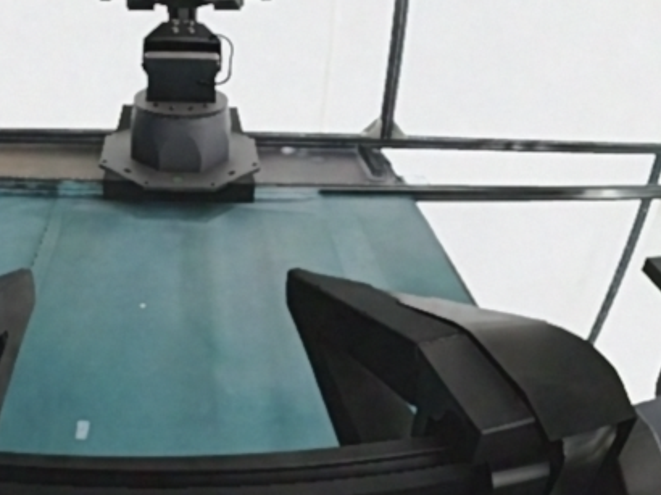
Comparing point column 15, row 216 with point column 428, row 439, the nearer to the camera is point column 428, row 439.
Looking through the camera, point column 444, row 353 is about 10 centimeters away.
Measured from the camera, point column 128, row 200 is 77 centimeters away.
